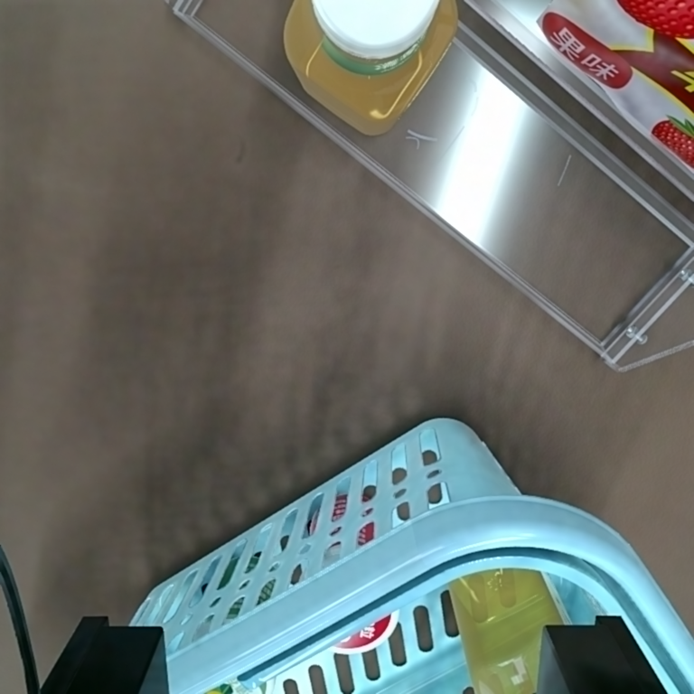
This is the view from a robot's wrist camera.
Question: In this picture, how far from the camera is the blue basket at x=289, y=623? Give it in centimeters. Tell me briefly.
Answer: Relative to the camera, the blue basket at x=289, y=623 sits at a depth of 22.2 cm.

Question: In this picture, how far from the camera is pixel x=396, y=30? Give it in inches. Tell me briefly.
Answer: From the viewpoint of this photo, pixel x=396, y=30 is 7.1 in away.

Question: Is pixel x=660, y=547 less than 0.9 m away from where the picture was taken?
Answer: yes

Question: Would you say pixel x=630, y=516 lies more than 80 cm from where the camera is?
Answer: no

